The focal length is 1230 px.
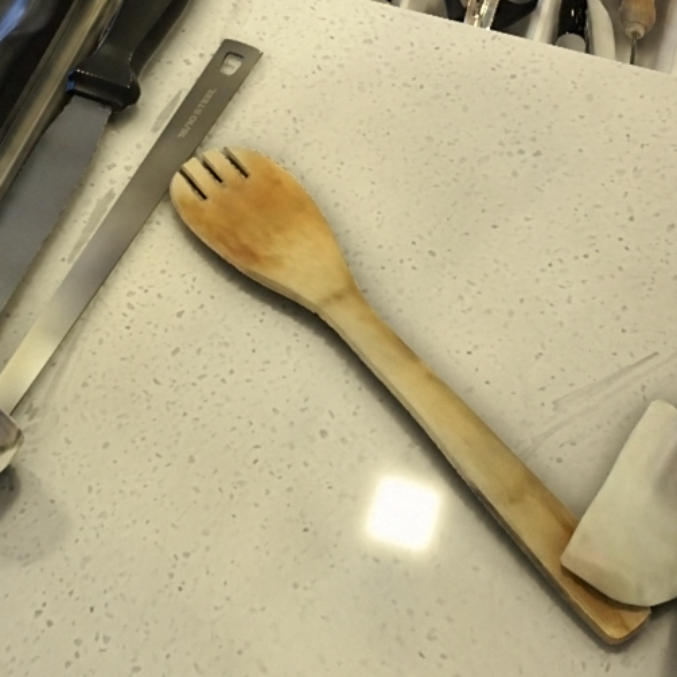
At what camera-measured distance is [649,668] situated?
48.0 centimetres

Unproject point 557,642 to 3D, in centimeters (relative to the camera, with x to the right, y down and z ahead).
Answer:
(8.7, 12.1, 48.4)

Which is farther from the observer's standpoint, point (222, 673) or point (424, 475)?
point (424, 475)

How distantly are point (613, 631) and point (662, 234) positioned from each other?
0.683ft

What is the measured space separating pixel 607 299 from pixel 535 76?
0.142 meters

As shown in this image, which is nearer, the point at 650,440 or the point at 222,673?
the point at 222,673

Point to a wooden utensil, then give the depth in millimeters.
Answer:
(310, 272), 557 millimeters

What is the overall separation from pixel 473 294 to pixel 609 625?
6.60 inches

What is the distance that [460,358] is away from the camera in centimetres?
55.3

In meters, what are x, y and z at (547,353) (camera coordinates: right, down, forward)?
(0.095, 0.007, 0.556)

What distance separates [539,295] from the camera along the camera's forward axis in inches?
22.56

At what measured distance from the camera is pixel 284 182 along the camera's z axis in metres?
0.595

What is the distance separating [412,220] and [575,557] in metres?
0.188

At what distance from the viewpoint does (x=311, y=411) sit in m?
0.535

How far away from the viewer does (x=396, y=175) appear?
607mm

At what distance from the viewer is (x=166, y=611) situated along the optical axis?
485 mm

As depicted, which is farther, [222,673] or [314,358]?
[314,358]

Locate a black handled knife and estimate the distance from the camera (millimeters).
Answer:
[124, 42], 619 millimeters

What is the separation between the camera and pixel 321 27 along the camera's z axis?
2.160 feet
